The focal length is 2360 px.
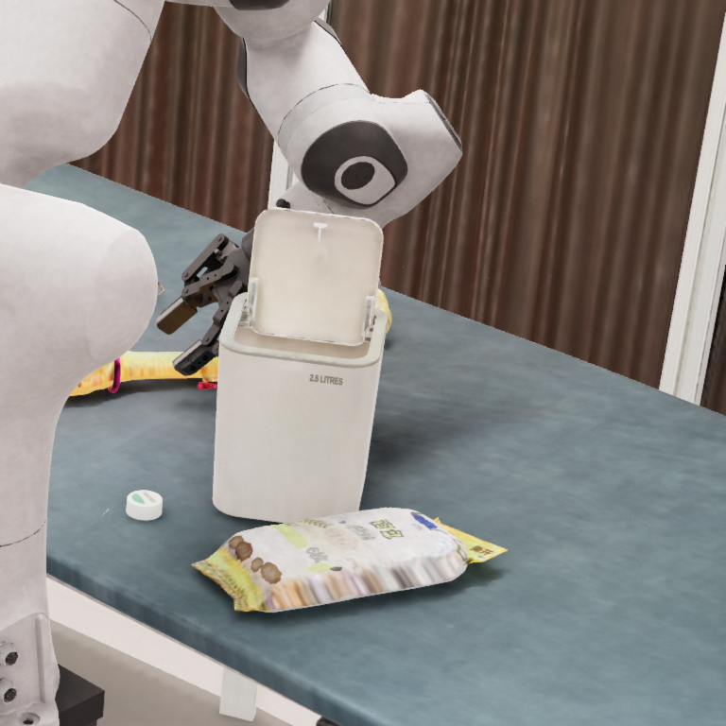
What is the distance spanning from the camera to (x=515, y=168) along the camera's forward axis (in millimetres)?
2598

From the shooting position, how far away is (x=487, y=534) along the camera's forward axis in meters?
2.070

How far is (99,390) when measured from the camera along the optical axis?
2.261 meters

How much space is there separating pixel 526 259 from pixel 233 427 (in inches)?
27.37

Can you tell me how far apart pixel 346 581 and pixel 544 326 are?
0.778 meters

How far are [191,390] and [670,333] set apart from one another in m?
0.550

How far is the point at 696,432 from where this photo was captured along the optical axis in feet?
7.577

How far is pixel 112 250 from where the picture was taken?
154.6cm

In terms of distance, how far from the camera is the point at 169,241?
8.649ft

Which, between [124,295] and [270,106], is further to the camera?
[270,106]

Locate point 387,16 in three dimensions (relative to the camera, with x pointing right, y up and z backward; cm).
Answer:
(2.7, 38.9, -265.2)

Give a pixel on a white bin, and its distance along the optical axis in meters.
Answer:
[289,427], 2.008 meters

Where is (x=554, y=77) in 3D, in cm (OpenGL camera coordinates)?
(20.5, 30.7, -253.4)

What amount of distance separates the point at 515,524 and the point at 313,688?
1.139ft

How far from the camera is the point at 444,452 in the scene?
2.213 m

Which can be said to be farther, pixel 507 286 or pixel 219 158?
pixel 219 158

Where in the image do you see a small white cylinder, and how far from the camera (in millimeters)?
(139, 504), 2026 millimeters

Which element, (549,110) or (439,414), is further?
(549,110)

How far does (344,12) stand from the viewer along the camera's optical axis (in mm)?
2687
